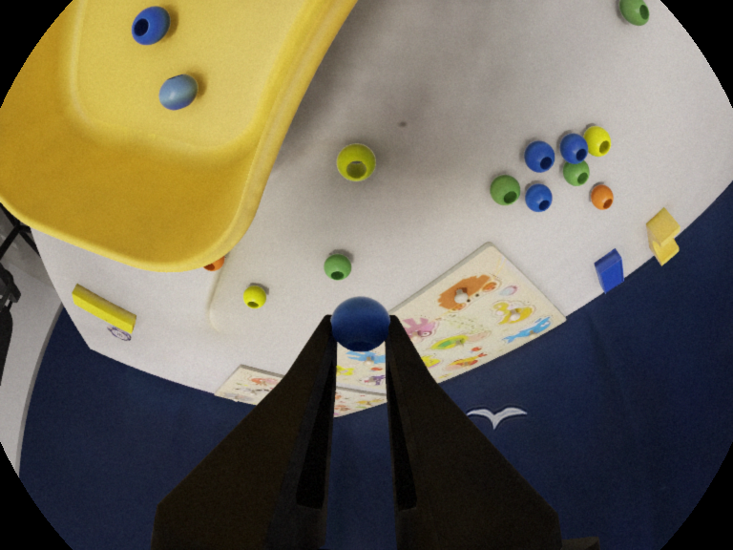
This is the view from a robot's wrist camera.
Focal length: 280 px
the sea animal puzzle board at (x=478, y=319) left/right of gripper: Right
finger-to-animal puzzle board at (x=229, y=383) gap: 0.411m
the yellow arch block at (x=660, y=229) left/right of gripper: Right
gripper advance to level with the yellow arch block at (x=660, y=229): 0.085m
fingertips to the sea animal puzzle board at (x=478, y=319) along approach axis: 0.113m
